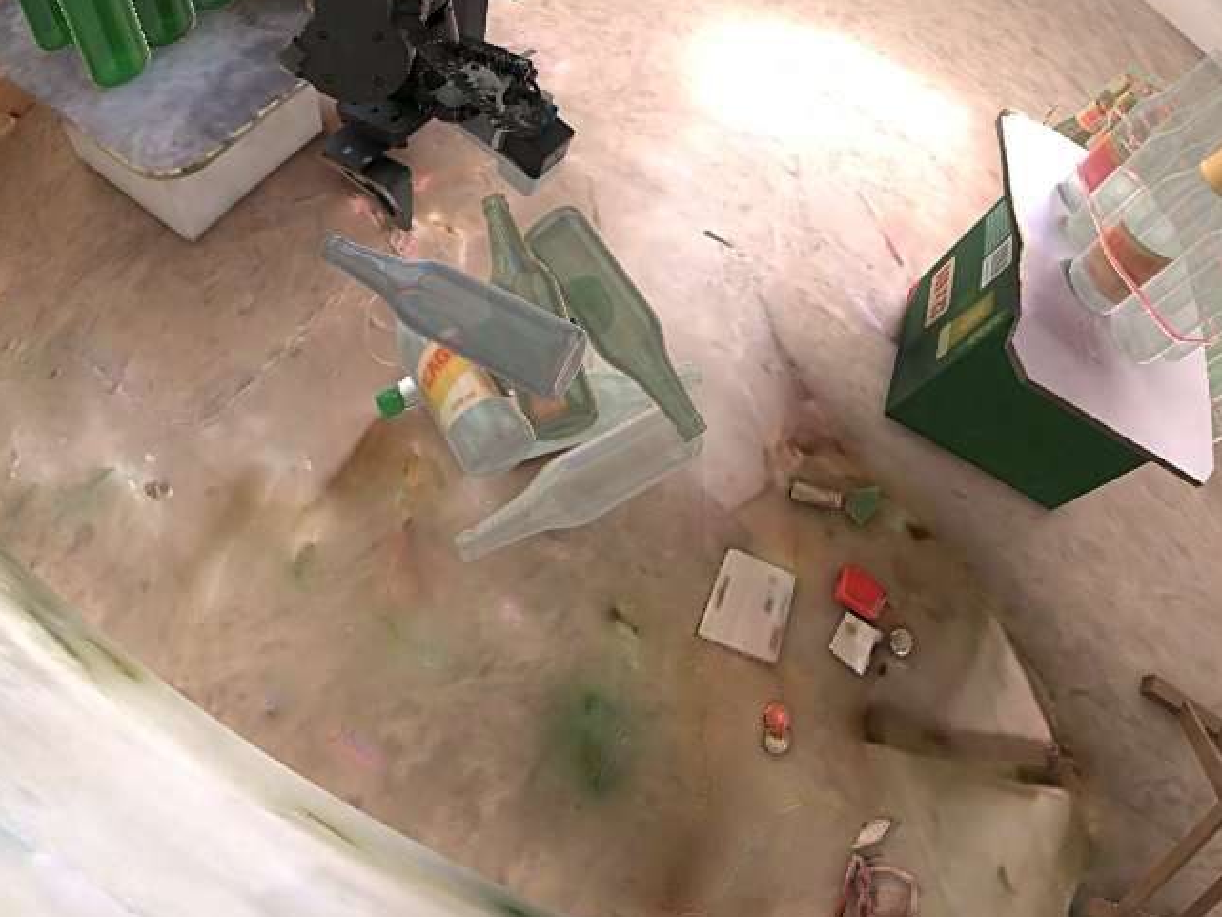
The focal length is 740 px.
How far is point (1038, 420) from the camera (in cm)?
74.8
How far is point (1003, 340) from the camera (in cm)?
68.0
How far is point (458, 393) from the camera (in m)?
0.651
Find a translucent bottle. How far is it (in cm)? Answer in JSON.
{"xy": [447, 294], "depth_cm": 62.6}
